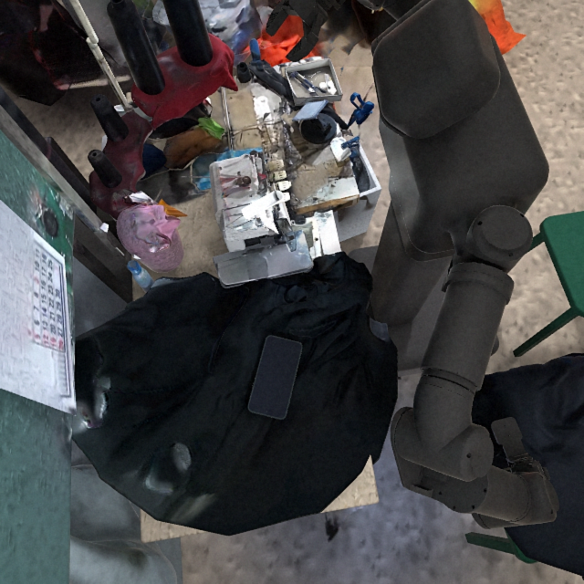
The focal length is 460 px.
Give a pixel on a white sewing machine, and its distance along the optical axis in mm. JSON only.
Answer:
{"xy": [261, 213], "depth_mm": 946}

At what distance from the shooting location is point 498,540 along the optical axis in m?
1.29

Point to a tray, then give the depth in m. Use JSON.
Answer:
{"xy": [311, 73], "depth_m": 1.323}

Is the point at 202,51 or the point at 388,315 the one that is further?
the point at 388,315

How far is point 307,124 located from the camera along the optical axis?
1.25m

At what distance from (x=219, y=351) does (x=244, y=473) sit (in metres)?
0.24

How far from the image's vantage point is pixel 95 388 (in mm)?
894

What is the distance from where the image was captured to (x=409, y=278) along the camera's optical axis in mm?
1179

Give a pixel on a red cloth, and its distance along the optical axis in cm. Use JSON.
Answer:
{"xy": [179, 75], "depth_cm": 111.7}

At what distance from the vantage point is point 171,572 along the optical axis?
0.96 meters

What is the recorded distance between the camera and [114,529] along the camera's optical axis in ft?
3.19

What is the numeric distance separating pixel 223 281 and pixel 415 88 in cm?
56.3

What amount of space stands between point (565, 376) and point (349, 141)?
816 millimetres

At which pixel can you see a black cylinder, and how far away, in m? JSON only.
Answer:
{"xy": [102, 113], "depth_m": 1.001}

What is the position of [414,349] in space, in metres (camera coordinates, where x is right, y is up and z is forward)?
(0.414, -0.195, 1.549)

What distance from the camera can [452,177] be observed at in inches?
26.91

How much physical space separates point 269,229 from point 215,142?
437mm

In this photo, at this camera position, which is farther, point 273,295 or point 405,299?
point 405,299

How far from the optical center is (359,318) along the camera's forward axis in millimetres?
1021

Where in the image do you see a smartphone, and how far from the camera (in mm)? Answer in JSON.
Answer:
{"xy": [286, 358], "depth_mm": 936}

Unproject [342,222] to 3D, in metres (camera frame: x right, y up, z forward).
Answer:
(0.198, 0.273, 1.796)

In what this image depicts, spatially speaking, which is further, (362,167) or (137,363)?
(362,167)
